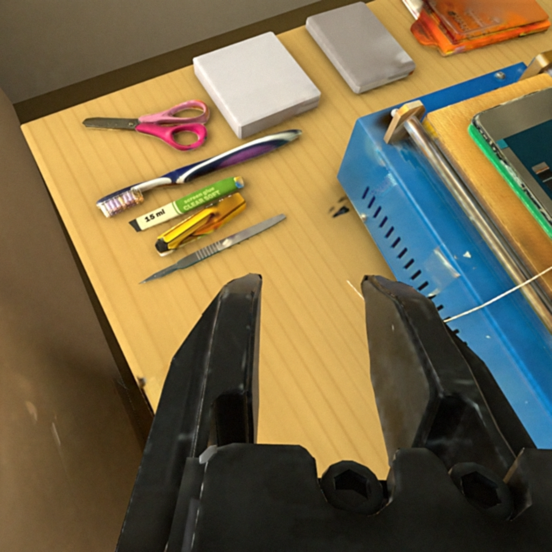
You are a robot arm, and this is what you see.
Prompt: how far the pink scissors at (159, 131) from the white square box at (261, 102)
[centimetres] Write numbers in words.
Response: ten centimetres

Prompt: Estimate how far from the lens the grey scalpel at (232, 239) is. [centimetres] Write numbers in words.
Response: thirty-four centimetres

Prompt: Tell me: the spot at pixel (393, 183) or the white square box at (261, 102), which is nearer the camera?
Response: the spot at pixel (393, 183)

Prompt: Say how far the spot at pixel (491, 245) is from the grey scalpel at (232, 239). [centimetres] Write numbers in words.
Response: twenty centimetres

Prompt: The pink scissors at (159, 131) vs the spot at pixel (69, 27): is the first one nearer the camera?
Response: yes

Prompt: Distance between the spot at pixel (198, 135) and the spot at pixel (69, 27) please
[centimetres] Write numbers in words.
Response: one hundred sixteen centimetres

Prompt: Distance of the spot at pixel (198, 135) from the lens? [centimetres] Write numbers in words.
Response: thirty-eight centimetres

